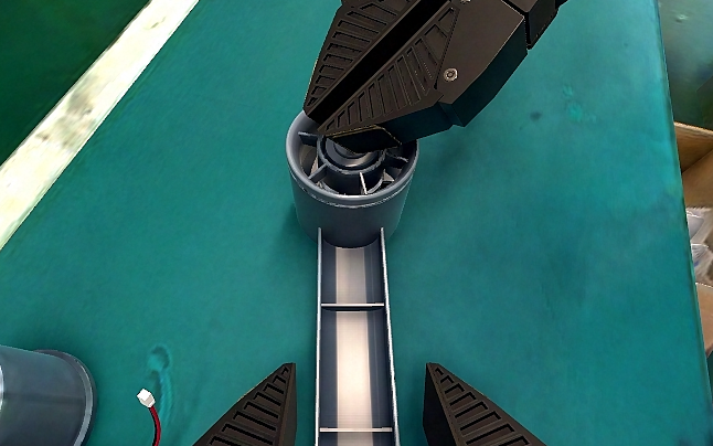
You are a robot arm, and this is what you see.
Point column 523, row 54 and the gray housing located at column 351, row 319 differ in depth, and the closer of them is point column 523, row 54.
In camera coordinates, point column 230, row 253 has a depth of 8.5 inches.
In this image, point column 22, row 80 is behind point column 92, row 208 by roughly 2.0 inches.
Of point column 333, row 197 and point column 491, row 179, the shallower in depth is point column 333, row 197.
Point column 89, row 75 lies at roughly 10.5 inches from the camera.
